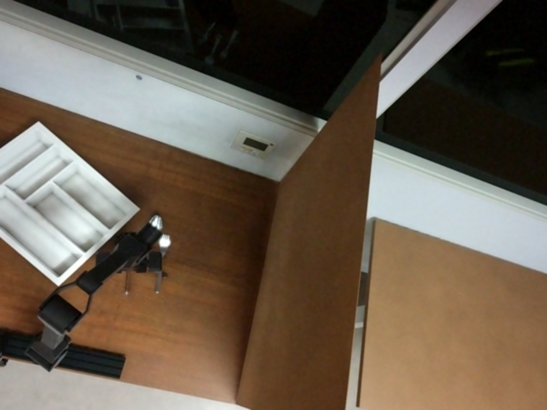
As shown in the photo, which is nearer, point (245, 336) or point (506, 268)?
point (245, 336)

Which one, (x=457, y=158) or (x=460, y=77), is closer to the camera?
(x=460, y=77)

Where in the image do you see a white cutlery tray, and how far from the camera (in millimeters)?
(63, 221), 1354 millimeters

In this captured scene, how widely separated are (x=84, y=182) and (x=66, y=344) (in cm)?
55.0

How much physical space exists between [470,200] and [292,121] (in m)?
0.727

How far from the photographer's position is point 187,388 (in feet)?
4.305

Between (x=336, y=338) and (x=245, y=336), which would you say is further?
(x=245, y=336)

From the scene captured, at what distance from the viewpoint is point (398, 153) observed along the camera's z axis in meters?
1.401

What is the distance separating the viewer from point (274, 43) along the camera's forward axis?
1.093 m

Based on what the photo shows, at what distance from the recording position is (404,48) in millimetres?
1017

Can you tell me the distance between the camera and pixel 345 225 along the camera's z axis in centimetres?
90.3

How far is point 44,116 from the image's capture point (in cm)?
144.6

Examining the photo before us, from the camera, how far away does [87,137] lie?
4.827ft

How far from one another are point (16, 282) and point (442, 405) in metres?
1.517

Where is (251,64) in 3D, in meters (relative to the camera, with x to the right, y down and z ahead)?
(-0.061, -0.389, 1.179)

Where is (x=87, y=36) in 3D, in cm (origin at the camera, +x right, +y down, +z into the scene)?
(-50.9, -46.3, 116.7)

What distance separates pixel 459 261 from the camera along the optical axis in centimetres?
183.8

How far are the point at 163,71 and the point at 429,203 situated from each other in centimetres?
105.0
